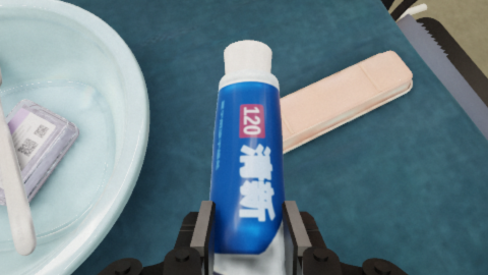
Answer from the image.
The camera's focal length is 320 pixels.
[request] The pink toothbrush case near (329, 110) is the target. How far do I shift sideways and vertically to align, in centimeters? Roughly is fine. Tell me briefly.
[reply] Needs 8 centimetres right and 2 centimetres up to point at the pink toothbrush case near (329, 110).
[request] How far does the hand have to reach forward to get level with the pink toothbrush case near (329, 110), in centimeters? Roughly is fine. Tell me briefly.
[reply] Something like 16 centimetres.
